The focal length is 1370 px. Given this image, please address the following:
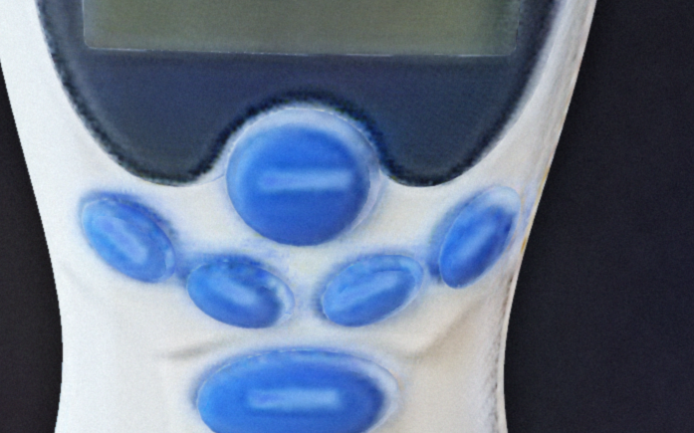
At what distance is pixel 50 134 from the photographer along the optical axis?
14.5cm

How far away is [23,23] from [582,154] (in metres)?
0.075

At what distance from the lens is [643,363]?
0.192 metres

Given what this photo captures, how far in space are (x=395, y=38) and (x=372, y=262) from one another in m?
0.026

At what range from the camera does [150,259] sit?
14.9cm

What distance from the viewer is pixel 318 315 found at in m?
0.155

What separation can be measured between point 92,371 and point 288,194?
0.107 ft

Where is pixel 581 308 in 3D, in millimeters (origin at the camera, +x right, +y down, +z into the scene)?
(32, 13, 188)

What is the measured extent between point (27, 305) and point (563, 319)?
0.239ft

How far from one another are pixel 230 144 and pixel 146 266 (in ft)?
0.055

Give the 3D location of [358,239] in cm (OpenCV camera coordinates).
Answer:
(0.1, 0.3, 15.1)

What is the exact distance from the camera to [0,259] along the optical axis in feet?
0.589

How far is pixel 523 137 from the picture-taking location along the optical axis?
0.487ft

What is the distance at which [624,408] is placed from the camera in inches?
7.68

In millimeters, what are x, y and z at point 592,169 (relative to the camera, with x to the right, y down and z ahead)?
(32, -6, 179)

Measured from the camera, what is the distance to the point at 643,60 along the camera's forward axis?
0.173m

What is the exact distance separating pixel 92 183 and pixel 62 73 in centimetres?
1.3

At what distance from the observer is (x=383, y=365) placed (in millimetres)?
158
